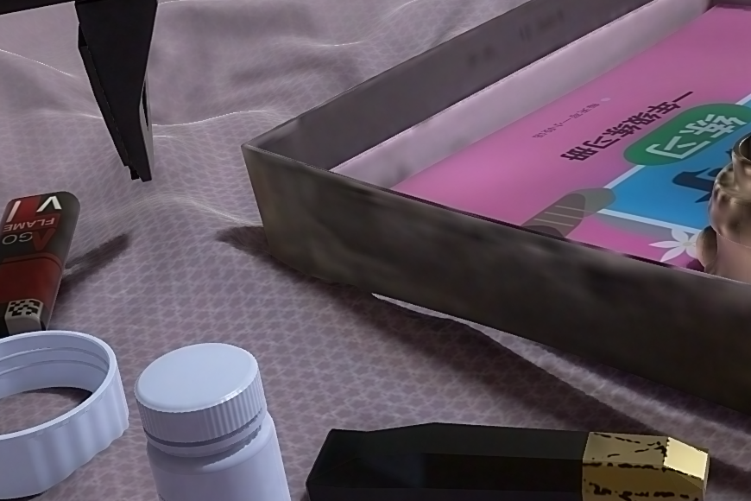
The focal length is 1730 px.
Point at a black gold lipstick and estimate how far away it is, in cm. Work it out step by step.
Pixel: (532, 492)
Edge pixels: (309, 472), (608, 482)
Size in the image = sqrt((608 - 309)^2 + (482 - 472)^2) = 299 px
Actual size ≈ 6.7 cm
Distance = focal length * actual size / size in the image = 1730 * 6.7 / 299 = 38.8 cm
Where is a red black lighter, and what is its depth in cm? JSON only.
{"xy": [39, 223], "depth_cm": 52.2}
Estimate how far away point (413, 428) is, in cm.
39.0
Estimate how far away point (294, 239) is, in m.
0.485
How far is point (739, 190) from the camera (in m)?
0.411
